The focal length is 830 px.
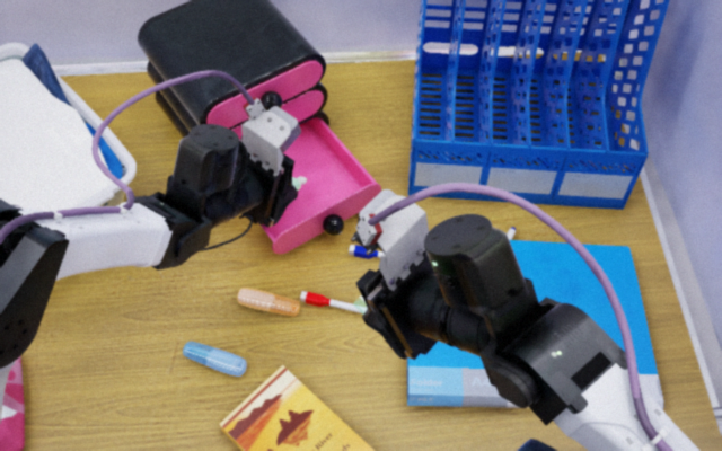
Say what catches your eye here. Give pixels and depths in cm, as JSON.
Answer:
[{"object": "blue highlighter", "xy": [217, 361], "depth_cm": 105.9}, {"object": "dark blue cloth", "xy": [38, 68], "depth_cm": 122.5}, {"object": "blue file rack", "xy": [549, 182], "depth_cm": 116.8}, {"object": "orange highlighter", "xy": [263, 301], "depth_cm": 110.7}, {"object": "white basket", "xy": [130, 161], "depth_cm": 112.7}]

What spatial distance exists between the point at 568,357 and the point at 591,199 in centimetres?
60.2

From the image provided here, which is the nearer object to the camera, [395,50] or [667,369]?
[667,369]

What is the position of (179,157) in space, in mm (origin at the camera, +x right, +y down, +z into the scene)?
(-201, -76, 928)

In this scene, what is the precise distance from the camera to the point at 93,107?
4.346 feet

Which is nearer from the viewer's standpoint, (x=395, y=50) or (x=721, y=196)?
(x=721, y=196)

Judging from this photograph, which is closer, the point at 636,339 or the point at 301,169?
the point at 636,339

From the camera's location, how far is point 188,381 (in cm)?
106.1

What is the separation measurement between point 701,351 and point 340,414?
48.1 centimetres

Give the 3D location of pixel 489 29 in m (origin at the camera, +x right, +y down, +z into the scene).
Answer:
(0.191, -0.292, 1.243)

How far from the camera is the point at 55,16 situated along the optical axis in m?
1.312

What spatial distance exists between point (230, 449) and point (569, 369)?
522 millimetres

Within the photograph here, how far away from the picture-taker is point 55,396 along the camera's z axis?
1.051 m

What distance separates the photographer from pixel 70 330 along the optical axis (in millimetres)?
1102

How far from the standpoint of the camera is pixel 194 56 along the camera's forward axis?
112.6cm

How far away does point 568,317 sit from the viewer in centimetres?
65.0

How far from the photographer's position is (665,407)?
103.7cm

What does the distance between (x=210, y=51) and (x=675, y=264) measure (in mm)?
721
